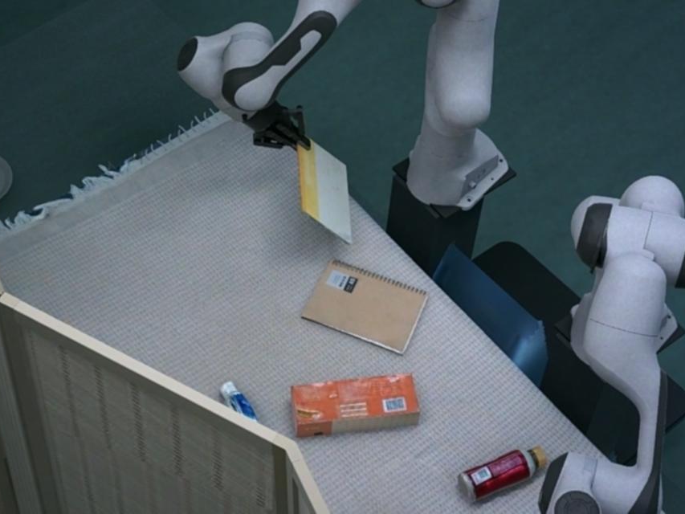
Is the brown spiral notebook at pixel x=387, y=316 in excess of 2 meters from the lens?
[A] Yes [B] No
A
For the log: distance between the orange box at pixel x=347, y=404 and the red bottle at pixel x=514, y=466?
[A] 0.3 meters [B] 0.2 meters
A
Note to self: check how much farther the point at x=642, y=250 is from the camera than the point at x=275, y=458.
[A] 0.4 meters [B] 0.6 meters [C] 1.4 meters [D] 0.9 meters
B
